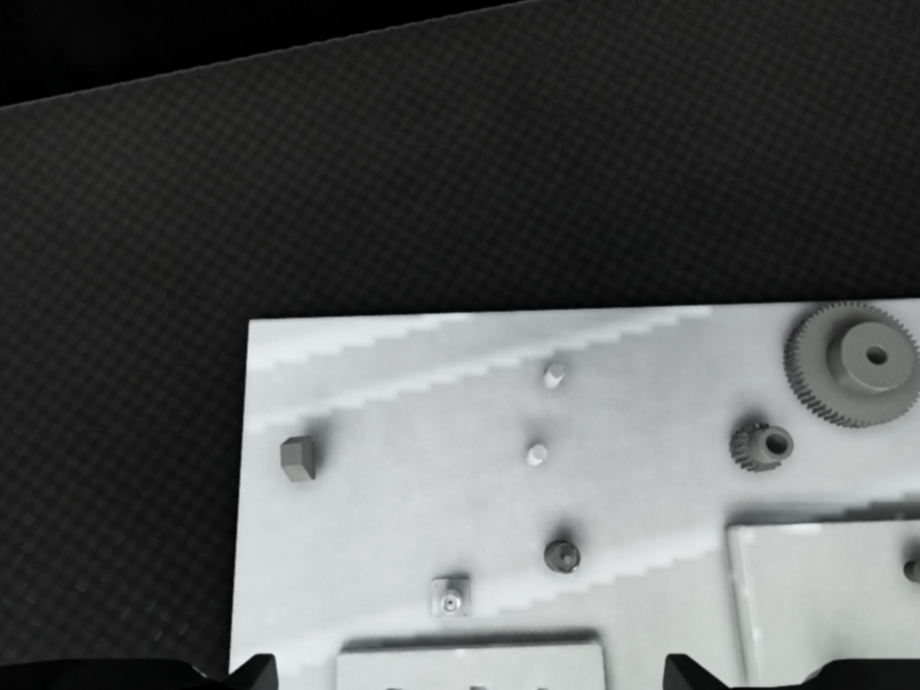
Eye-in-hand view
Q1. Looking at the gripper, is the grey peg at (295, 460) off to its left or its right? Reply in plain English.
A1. Should be left.

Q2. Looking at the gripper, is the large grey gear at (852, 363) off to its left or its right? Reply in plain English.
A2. Should be right.

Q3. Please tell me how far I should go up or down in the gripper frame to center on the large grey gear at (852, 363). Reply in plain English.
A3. Move the gripper 44 mm up.

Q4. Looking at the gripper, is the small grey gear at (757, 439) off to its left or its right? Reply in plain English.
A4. Should be right.

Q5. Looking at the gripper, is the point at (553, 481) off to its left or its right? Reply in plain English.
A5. Should be right.

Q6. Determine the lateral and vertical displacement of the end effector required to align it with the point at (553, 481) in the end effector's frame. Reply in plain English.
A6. You'd move 42 mm right and 13 mm down.

